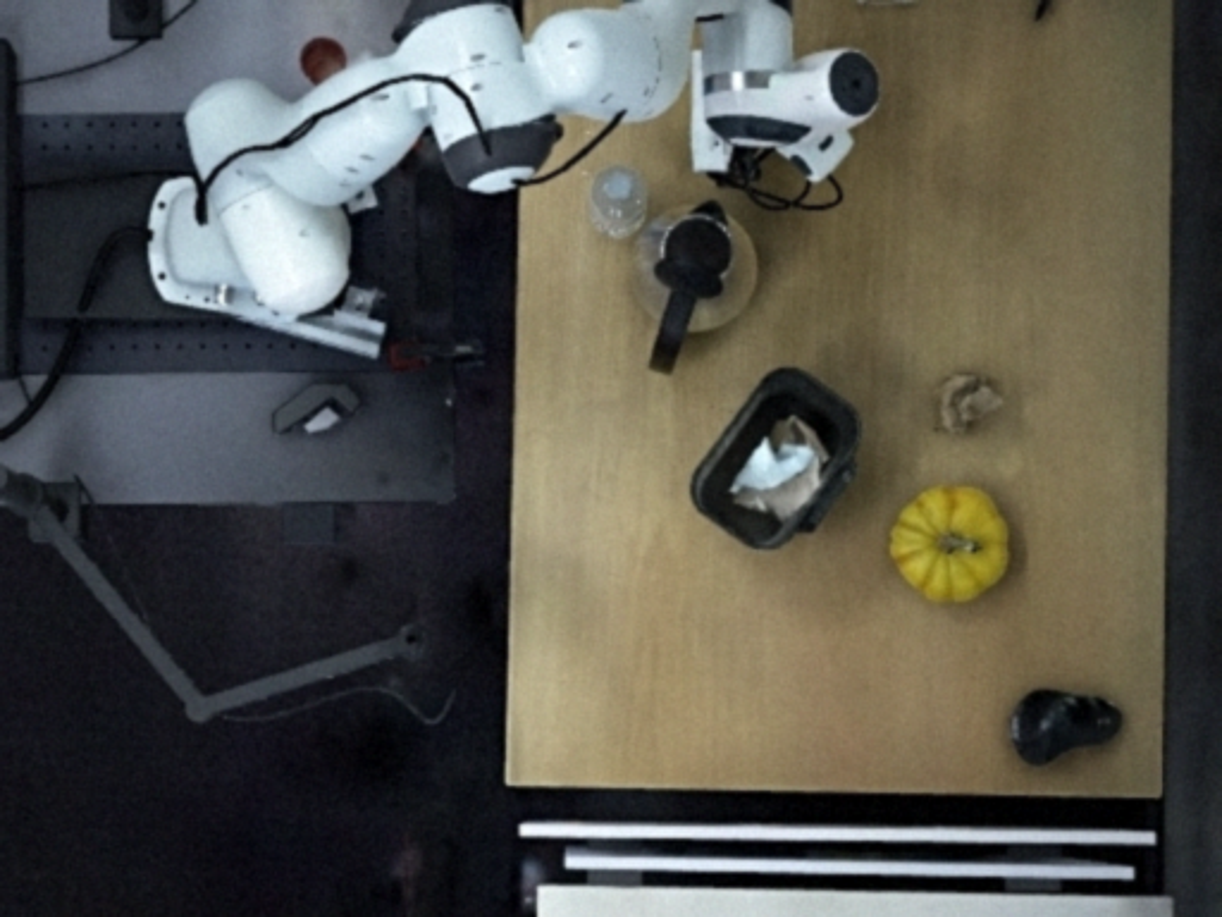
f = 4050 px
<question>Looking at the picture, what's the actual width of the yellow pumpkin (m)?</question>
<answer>0.13</answer>
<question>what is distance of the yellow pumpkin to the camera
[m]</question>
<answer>4.48</answer>
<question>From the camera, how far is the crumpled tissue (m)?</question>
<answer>4.42</answer>
